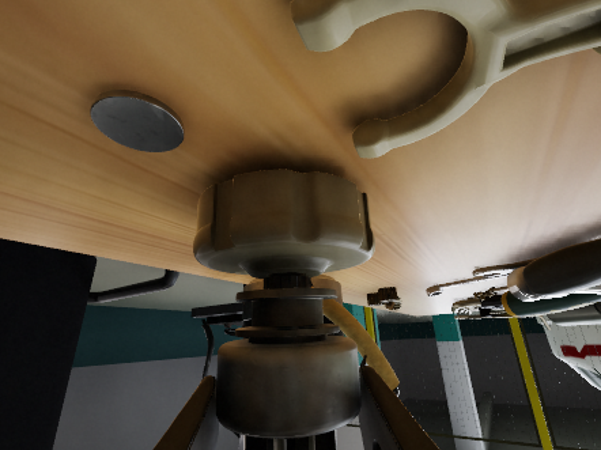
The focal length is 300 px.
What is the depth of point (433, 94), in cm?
6.2
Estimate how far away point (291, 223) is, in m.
0.074
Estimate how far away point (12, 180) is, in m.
0.085
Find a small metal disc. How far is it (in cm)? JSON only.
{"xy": [146, 128], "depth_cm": 6.4}
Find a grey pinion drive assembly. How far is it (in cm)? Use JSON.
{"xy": [294, 415], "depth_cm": 7.0}
